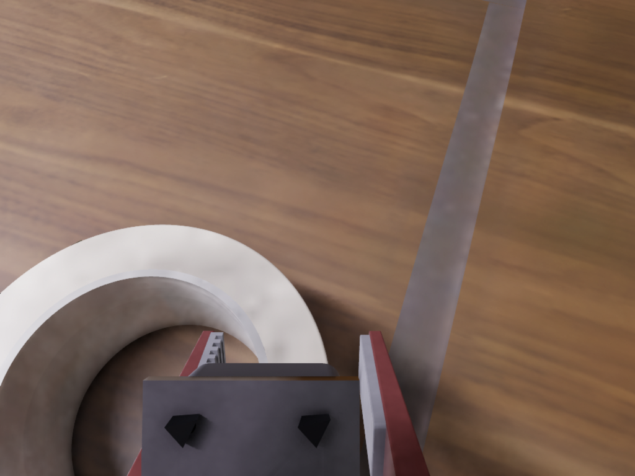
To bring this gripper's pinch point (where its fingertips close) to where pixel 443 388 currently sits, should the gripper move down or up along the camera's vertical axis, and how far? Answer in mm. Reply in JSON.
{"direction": "down", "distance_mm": 19}

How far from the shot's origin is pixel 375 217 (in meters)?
0.222

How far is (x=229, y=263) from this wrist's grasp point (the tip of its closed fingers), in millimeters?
37

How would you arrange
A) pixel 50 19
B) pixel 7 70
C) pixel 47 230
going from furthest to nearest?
pixel 50 19 > pixel 7 70 > pixel 47 230

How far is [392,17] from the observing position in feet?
0.951

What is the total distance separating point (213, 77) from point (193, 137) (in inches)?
1.73

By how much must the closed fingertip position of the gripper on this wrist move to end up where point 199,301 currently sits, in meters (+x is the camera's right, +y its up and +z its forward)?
(-0.034, 0.017, 0.013)

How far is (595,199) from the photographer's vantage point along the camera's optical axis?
225 mm

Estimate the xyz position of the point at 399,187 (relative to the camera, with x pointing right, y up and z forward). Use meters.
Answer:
(0.039, 0.024, 0.230)

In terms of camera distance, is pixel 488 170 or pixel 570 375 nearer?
pixel 570 375

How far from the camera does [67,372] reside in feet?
0.557

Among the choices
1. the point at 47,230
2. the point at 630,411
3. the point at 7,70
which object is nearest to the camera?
the point at 630,411

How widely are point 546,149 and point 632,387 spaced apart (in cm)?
11.7

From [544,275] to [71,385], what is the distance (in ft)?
0.640

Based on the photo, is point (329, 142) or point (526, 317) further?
point (329, 142)

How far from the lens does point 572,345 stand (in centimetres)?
19.2

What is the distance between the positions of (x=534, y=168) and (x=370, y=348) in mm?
144

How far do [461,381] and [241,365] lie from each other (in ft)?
0.443

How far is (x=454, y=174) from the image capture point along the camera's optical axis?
0.764ft

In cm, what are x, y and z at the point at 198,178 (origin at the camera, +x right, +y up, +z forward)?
(-5.8, 2.9, 23.4)

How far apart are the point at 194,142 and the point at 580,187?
19.2 cm

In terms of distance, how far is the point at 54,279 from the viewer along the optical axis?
15.5 centimetres

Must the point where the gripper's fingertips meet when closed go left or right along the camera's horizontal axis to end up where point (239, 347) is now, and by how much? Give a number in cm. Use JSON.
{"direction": "left", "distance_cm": 2.4}

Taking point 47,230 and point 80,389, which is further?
point 47,230

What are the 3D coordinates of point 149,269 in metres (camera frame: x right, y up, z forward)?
(-0.055, -0.010, 0.156)

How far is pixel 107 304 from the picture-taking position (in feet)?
0.538

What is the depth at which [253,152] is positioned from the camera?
0.792 feet
